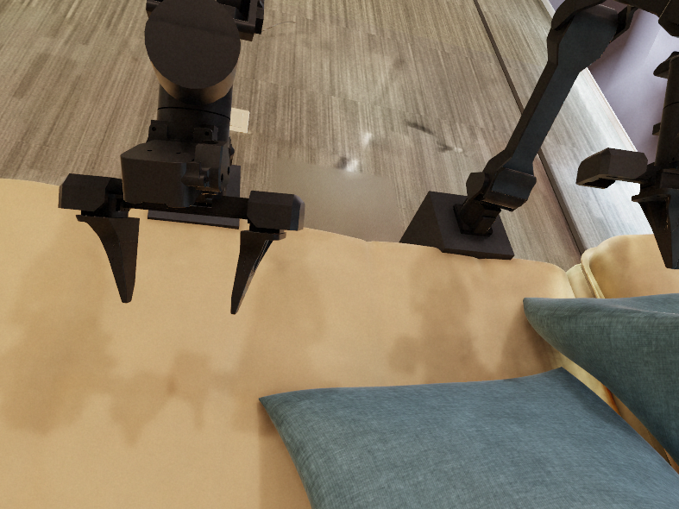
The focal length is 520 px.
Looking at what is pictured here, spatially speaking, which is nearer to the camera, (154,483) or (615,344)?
(154,483)

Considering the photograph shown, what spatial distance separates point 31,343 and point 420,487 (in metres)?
0.483

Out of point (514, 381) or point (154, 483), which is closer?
point (154, 483)

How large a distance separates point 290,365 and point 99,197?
1.258 feet

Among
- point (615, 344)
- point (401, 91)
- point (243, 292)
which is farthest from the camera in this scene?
point (401, 91)

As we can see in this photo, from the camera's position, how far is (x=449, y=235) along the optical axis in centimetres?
95.0

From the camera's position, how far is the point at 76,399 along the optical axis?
0.596 metres

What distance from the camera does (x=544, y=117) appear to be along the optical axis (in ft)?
2.667

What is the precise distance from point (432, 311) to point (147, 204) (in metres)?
0.535

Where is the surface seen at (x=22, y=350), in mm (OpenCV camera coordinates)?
(-379, 115, 612)

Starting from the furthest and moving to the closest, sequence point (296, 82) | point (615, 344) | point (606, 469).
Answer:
1. point (296, 82)
2. point (615, 344)
3. point (606, 469)

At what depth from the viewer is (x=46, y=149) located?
135.7cm

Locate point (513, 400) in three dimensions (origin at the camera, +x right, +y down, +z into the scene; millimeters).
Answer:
(197, 166, 601)

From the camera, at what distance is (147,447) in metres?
0.587

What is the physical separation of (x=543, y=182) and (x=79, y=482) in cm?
175.5

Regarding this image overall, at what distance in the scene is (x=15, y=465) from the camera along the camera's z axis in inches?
21.12

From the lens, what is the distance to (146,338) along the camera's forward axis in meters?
0.667

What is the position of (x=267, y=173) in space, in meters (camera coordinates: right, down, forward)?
(-0.211, -0.238, 1.534)

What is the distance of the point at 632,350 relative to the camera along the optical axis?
1.942 feet

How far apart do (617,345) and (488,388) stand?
15.2 cm

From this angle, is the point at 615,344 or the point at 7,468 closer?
the point at 7,468

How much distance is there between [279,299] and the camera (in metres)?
0.765

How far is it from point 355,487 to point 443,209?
0.630 metres
